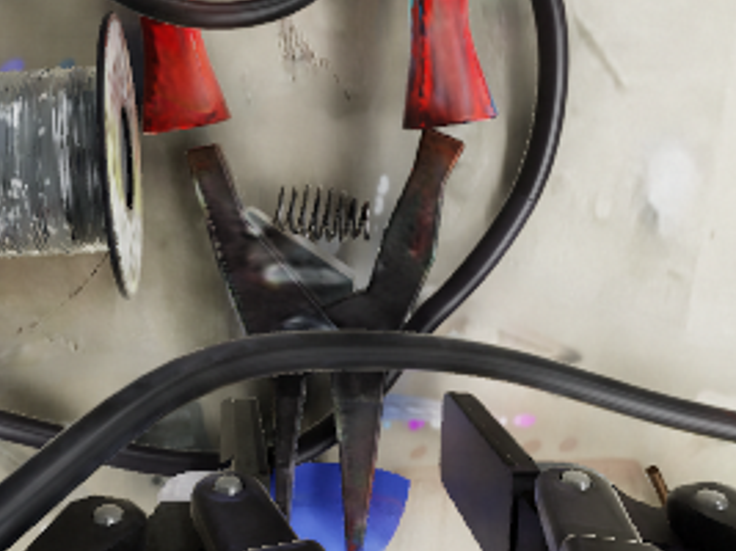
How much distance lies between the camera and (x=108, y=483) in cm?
17.0

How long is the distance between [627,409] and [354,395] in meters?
0.06

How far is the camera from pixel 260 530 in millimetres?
106

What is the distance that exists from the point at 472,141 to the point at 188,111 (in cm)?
6.5

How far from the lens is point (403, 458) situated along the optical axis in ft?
0.60

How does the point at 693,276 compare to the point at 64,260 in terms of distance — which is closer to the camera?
the point at 64,260

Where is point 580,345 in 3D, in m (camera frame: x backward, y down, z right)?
(-0.187, 0.016, 0.049)

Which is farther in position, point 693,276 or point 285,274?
point 693,276

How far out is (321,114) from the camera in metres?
0.16

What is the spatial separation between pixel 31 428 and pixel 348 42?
110 millimetres

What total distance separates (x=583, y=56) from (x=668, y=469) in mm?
103

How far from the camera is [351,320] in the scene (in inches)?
6.05

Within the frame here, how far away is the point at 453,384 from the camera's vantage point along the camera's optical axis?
0.598 feet

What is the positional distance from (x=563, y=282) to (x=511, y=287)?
0.041 ft

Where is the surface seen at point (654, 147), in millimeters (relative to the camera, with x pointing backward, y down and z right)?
(-179, -30, 64)

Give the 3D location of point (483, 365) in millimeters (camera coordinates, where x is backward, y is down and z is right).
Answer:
(-157, 17, 22)

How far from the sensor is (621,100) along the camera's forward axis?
0.571 feet

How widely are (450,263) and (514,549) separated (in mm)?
62

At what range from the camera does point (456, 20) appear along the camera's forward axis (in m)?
0.13

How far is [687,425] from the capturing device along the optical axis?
18.0 cm
